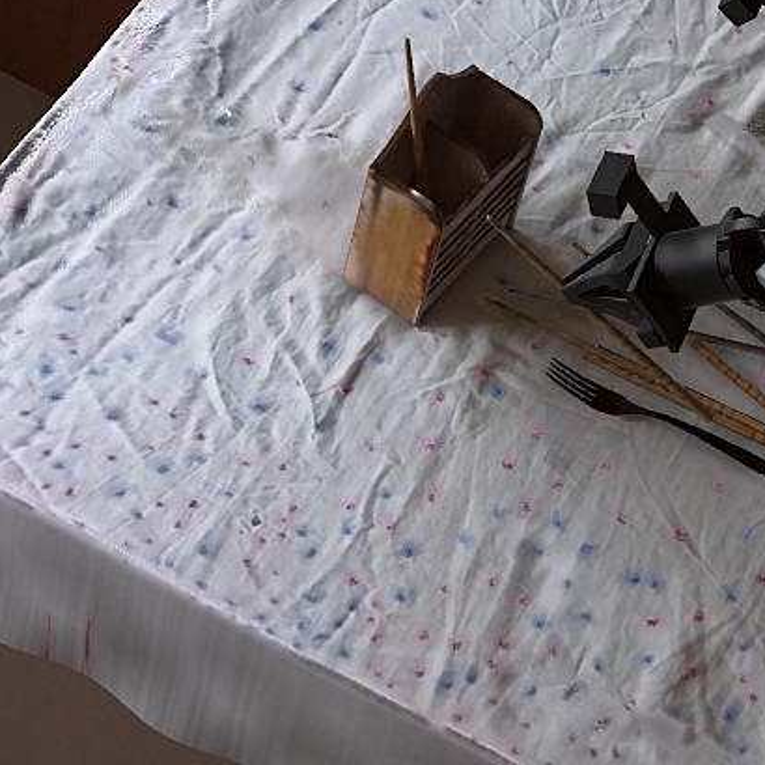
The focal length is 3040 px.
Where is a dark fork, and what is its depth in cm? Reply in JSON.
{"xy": [747, 458], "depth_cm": 235.9}
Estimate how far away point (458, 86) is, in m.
2.37
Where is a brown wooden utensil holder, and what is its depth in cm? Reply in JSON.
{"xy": [471, 187], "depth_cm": 236.4}
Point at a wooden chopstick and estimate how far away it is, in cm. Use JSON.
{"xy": [702, 409], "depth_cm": 230.9}
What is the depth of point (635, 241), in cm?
220.4
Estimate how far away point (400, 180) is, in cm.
238.2
